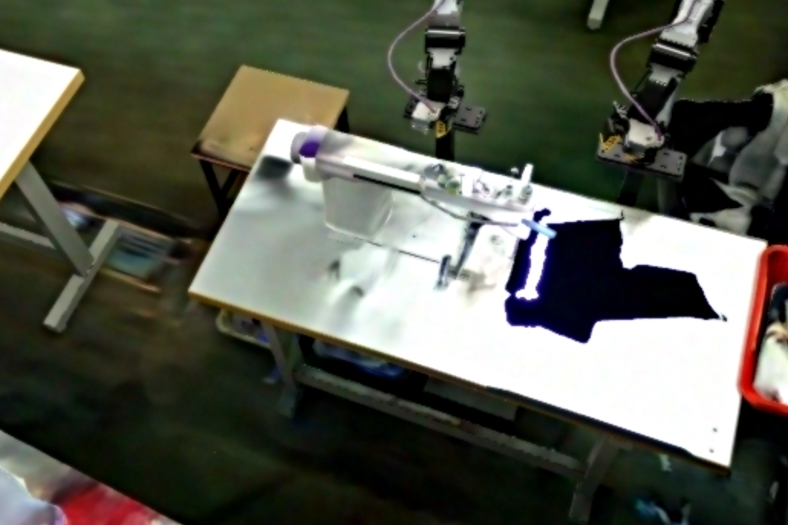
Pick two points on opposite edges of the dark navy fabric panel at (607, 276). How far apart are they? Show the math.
Actual size ~ 41.5 cm
Edges: (509, 275), (697, 278)
Size in pixels = sqrt((697 - 509)**2 + (278 - 275)**2) = 188 px
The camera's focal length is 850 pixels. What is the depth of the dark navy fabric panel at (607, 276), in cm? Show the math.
Depth = focal length * actual size / size in pixels = 850 * 41.5 / 188 = 187.6 cm
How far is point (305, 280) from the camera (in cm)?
204.1
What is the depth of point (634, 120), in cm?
176.0
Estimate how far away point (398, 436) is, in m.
2.595
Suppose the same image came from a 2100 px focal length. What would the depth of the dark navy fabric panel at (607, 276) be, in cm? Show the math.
Depth = focal length * actual size / size in pixels = 2100 * 41.5 / 188 = 463.6 cm
